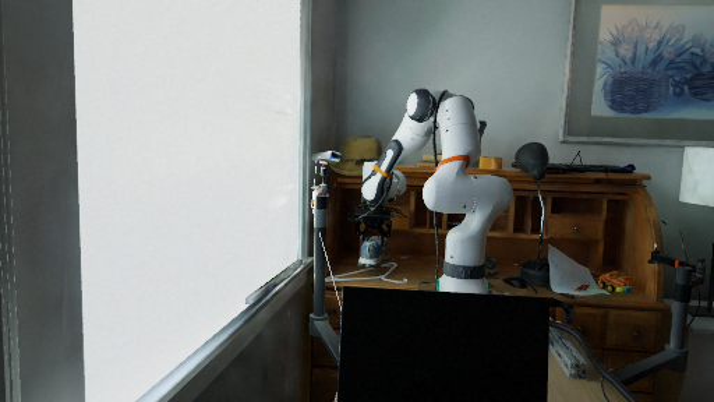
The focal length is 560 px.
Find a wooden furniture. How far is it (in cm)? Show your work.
Location: (568, 229)
Edges: (548, 227), (603, 229)
Size in pixels = √((603 − 548)² + (229 − 227)²) = 55 px
Actual size ≈ 21.5 cm
Depth = focal length × actual size / size in pixels = 560 × 21.5 / 55 = 218.9 cm
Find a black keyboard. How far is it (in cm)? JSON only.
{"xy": [618, 170], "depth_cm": 221.8}
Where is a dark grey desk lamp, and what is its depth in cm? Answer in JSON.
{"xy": [534, 164], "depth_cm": 210.2}
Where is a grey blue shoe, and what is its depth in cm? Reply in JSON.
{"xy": [367, 257], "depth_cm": 211.8}
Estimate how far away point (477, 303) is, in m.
0.975
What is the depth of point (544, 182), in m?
2.252
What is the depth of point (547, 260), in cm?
215.2
